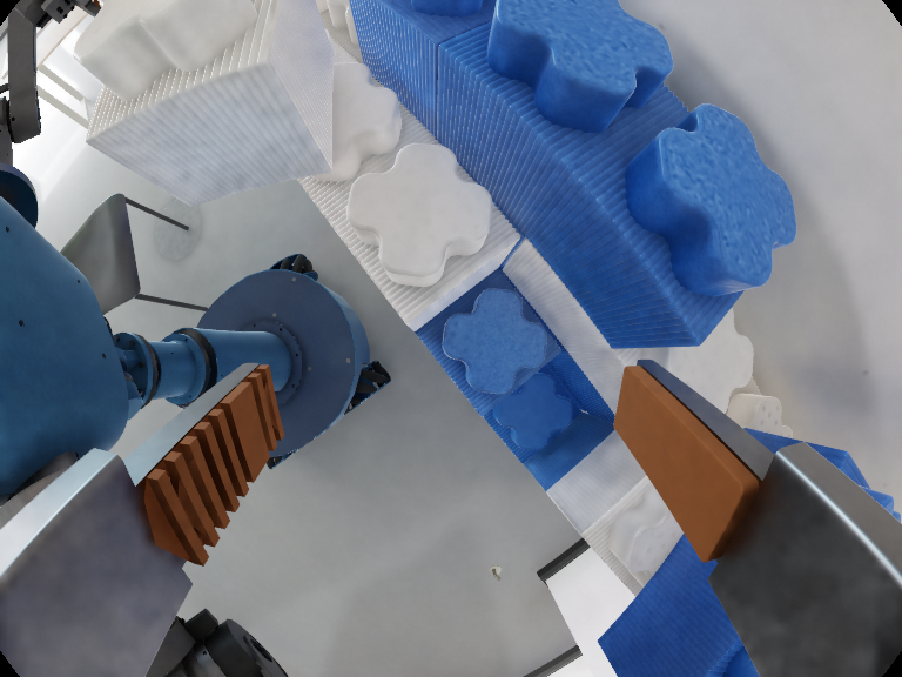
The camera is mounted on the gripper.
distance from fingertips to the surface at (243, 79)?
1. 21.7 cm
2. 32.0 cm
1. 21.7 cm
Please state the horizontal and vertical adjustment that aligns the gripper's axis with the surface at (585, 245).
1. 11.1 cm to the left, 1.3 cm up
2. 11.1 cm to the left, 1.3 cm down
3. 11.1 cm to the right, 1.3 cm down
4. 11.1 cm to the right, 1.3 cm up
4. 11.1 cm to the right, 1.3 cm up
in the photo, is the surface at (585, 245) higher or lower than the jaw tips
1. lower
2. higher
2. higher
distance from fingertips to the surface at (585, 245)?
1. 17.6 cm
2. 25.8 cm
2. 25.8 cm
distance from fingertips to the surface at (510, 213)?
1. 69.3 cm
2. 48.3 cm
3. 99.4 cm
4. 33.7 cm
4. 33.7 cm
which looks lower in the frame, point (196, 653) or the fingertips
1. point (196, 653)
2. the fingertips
1. point (196, 653)
